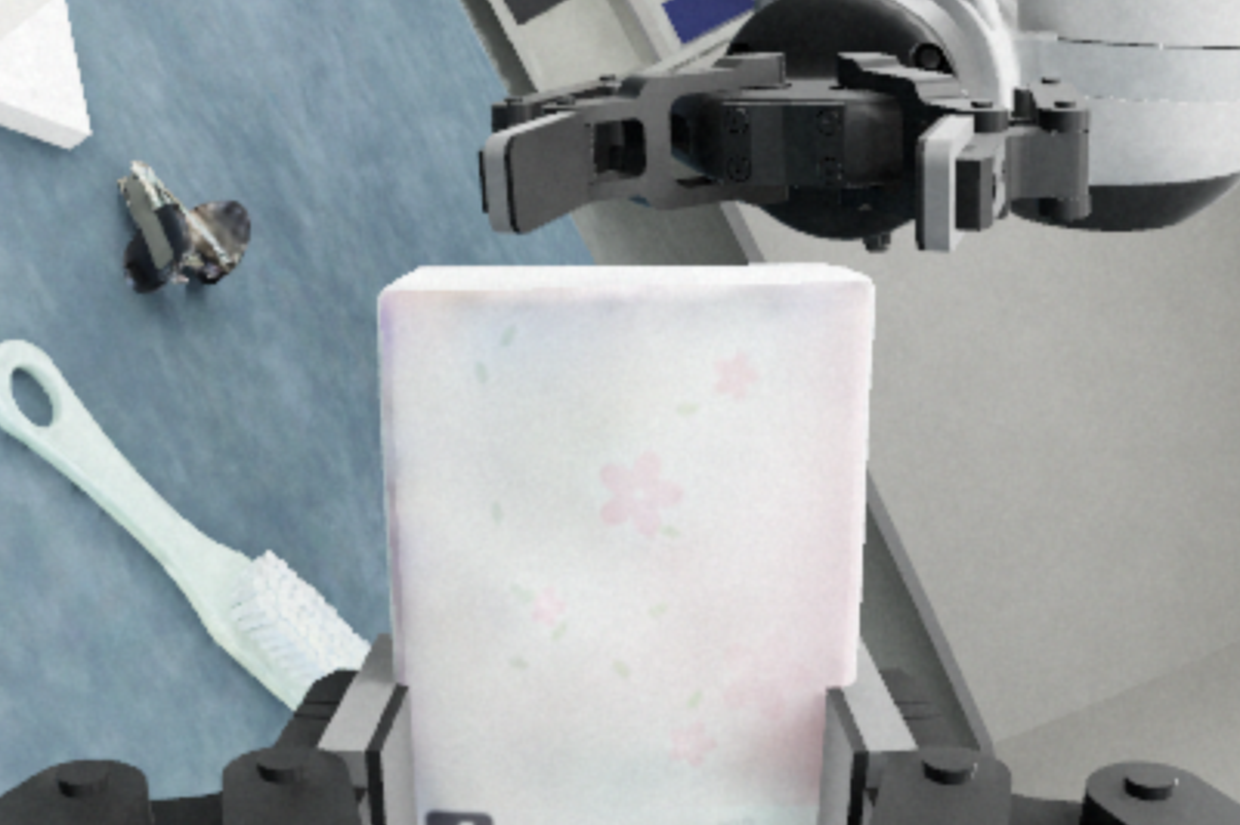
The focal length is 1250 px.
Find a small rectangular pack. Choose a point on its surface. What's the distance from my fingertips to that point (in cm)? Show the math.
Where the fingertips would meet: at (617, 721), depth ≈ 15.0 cm
Small rectangular pack: at (601, 610), depth ≈ 13.2 cm
Ahead = object depth − fingertip depth = 13.2 − 15.0 = -1.8 cm
Right of the fingertips ≈ -0.3 cm
Down from the fingertips ≈ -1.8 cm
Total distance = √(ahead² + right² + down²) = √((-1.8)² + (-0.3)² + (-1.8)²) = 2.6 cm
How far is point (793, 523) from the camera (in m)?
0.130
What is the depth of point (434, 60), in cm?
76.3
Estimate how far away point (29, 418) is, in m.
0.320
